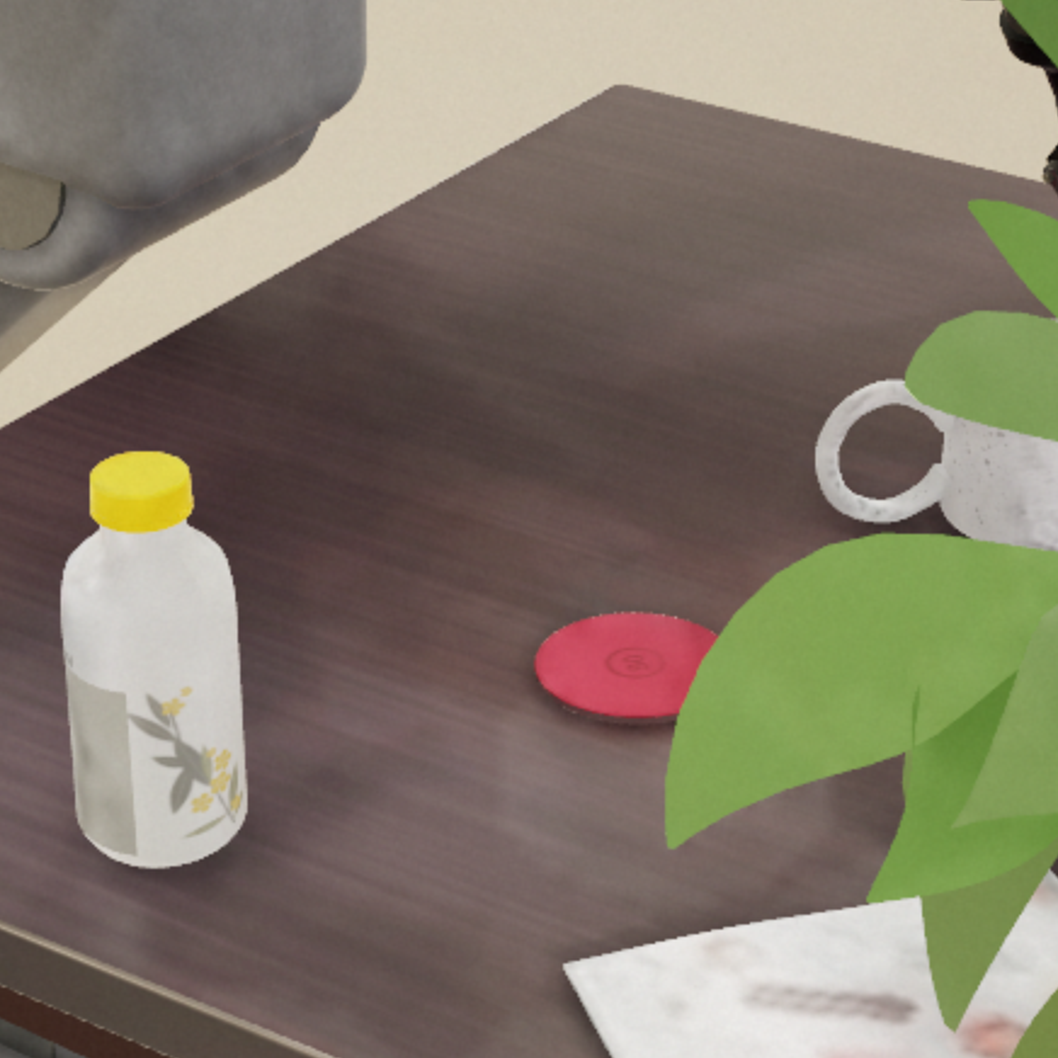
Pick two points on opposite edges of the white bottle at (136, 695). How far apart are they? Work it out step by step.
True size ≈ 6.8 cm
Endpoints: (68, 699), (239, 690)
Apparent size = √((239 - 68)² + (699 - 690)²) = 171 px
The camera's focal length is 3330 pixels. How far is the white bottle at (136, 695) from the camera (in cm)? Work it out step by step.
Depth = focal length × true size / apparent size = 3330 × 6.8 / 171 = 132.4 cm
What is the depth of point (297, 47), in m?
1.72
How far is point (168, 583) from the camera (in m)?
1.29
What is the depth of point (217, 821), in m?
1.34
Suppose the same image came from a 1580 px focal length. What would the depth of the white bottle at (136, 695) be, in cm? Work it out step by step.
Depth = focal length × true size / apparent size = 1580 × 6.8 / 171 = 62.8 cm
